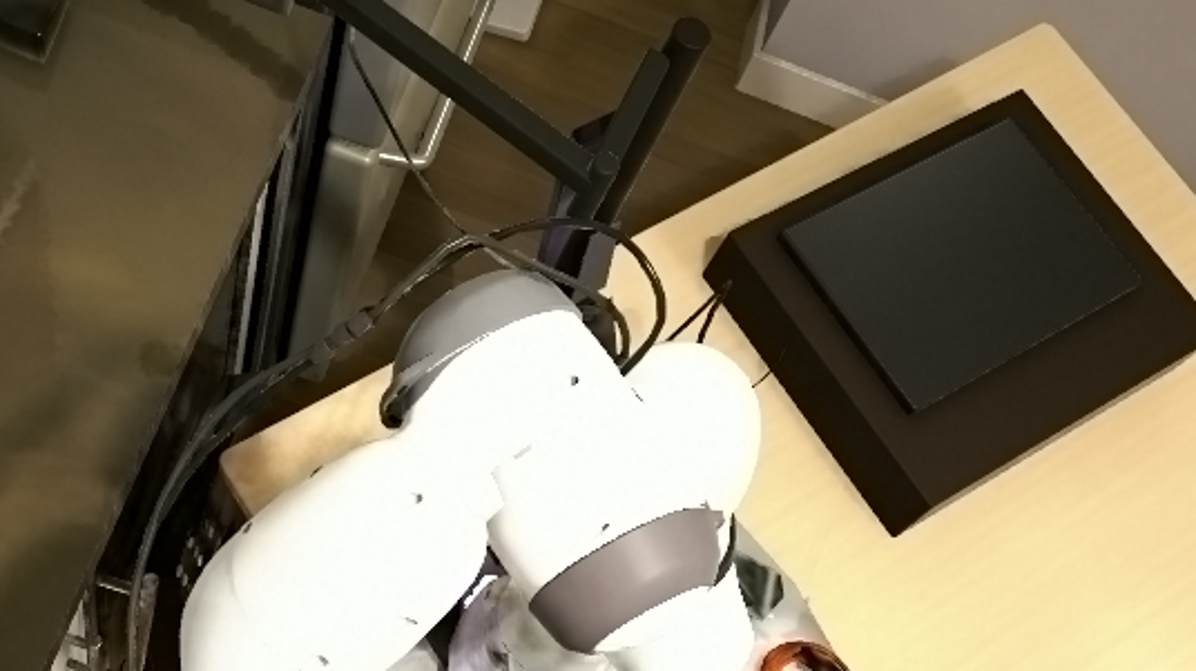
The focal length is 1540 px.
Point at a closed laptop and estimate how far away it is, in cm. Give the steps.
Position in the image: (1000, 253)
Endpoints: (906, 167), (1014, 356)
Apparent size = √((1014 - 906)² + (356 - 167)²) = 218 px
Physical size ≈ 23.9 cm
Depth = focal length × physical size / apparent size = 1540 × 23.9 / 218 = 168.8 cm
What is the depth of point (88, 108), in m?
1.482
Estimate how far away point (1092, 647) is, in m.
1.612
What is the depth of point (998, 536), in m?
1.644
